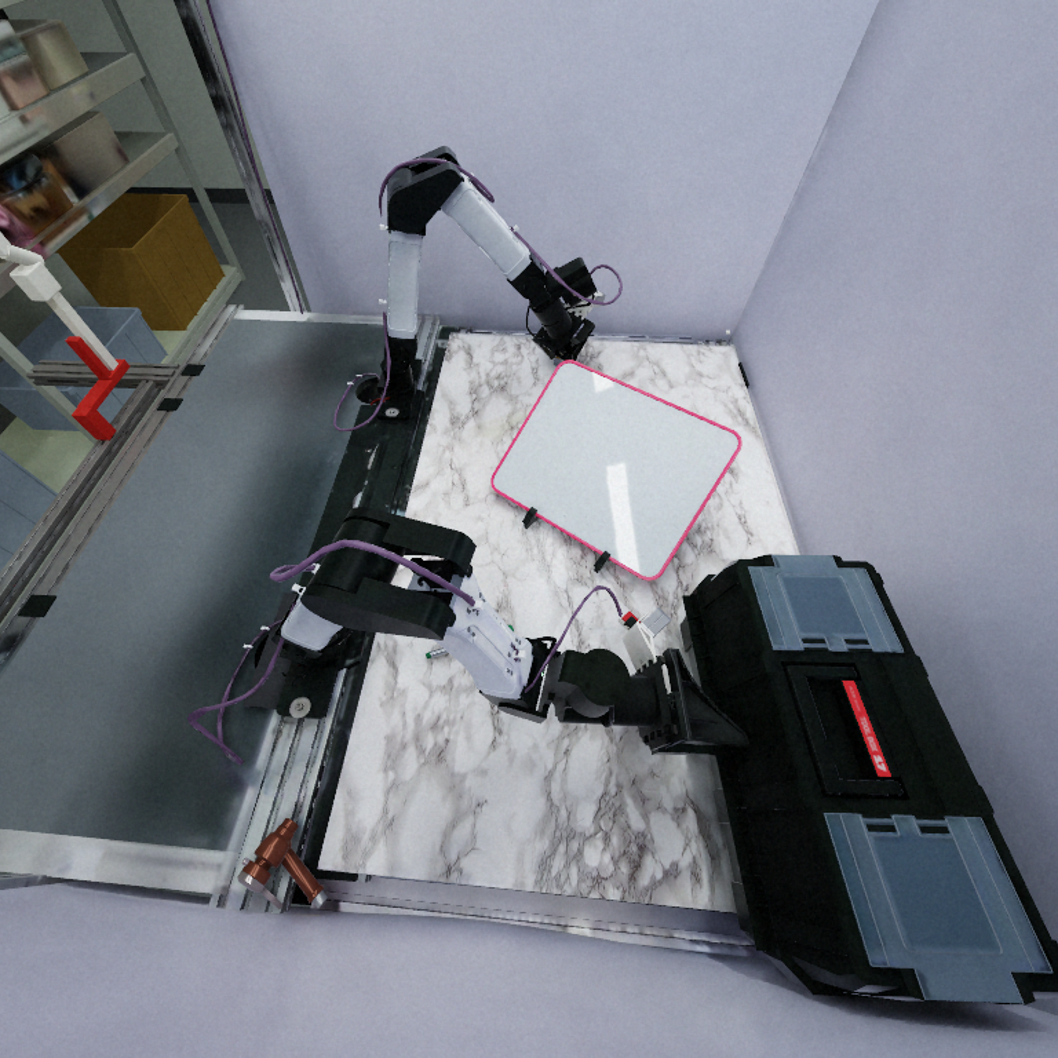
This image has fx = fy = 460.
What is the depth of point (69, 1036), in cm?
22.0
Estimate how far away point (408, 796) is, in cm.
61.3
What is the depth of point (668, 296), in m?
1.12
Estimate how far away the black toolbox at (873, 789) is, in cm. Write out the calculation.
Actual size ≈ 24.9 cm
Endpoints: (730, 858), (960, 748)
Size in pixels = sqrt((960 - 730)^2 + (858 - 748)^2) = 255 px
Distance = focal length * actual size / size in pixels = 460 * 24.9 / 255 = 44.9 cm
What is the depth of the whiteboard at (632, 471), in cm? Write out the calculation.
Actual size ≈ 35.0 cm
Endpoints: (530, 411), (701, 512)
Size in pixels = sqrt((701 - 530)^2 + (512 - 411)^2) = 199 px
Distance = focal length * actual size / size in pixels = 460 * 35.0 / 199 = 80.9 cm
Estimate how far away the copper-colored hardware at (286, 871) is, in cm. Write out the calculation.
Actual size ≈ 10.2 cm
Endpoints: (259, 844), (320, 905)
Size in pixels = sqrt((320 - 259)^2 + (905 - 844)^2) = 86 px
Distance = focal length * actual size / size in pixels = 460 * 10.2 / 86 = 54.6 cm
